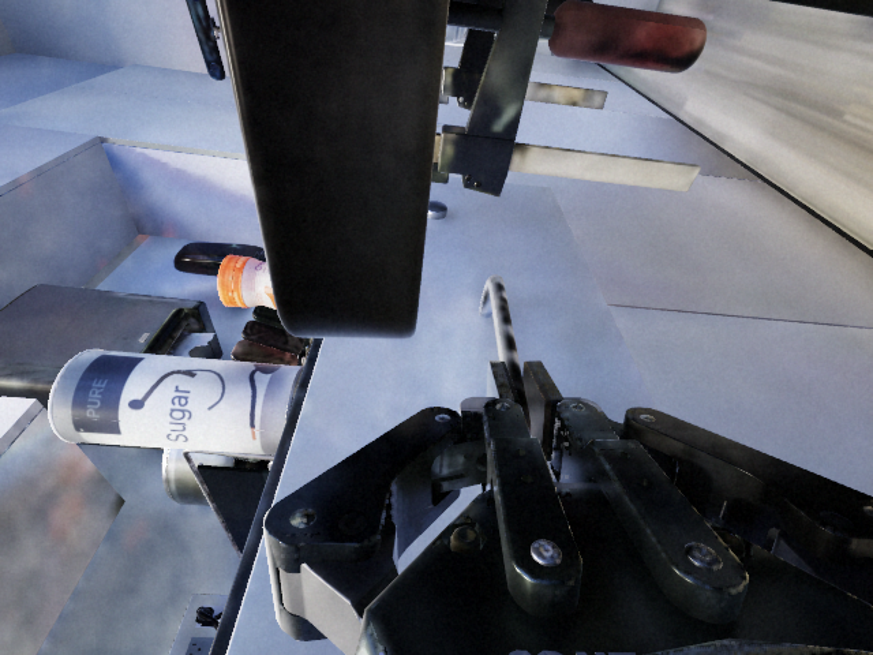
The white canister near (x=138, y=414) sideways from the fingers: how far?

Left by 26 centimetres.

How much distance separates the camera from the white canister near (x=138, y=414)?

Around 31 centimetres.

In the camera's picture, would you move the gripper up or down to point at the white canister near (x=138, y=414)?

Down.

